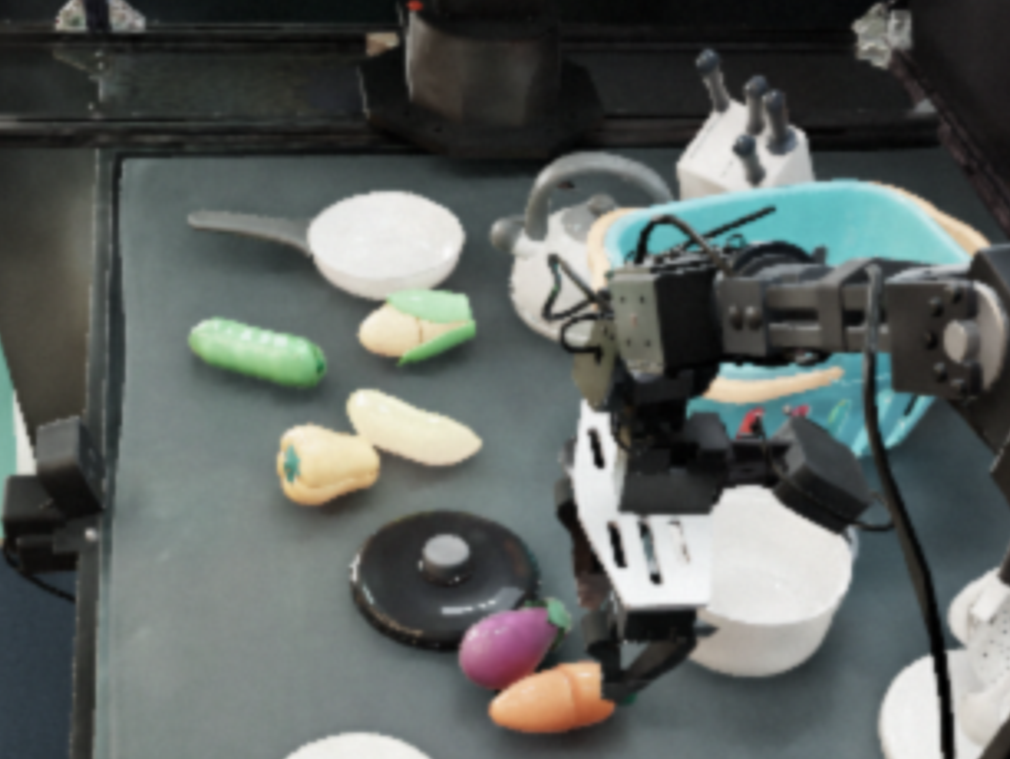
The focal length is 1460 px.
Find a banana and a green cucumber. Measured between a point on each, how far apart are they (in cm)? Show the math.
Banana: at (434, 437), depth ≈ 93.8 cm
Green cucumber: at (305, 371), depth ≈ 98.1 cm
Difference across the image ≈ 10.4 cm
Depth difference = 98.1 − 93.8 = 4.3 cm
Distance = √(difference across the image² + depth difference²) = √(10.4² + 4.3²) = 11.3 cm
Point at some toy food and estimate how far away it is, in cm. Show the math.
Position in the image: (308, 463)
Opposite edges: (277, 465), (379, 465)
Apparent span = 379 − 277 = 102 px
Actual span ≈ 6.3 cm
Distance = focal length × actual span ÷ apparent span = 1460 × 6.3 ÷ 102 = 90.2 cm
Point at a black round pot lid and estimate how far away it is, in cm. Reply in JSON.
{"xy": [450, 552], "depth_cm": 86.5}
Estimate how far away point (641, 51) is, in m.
1.406
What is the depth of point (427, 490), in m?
0.945
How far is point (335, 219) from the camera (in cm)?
111.4
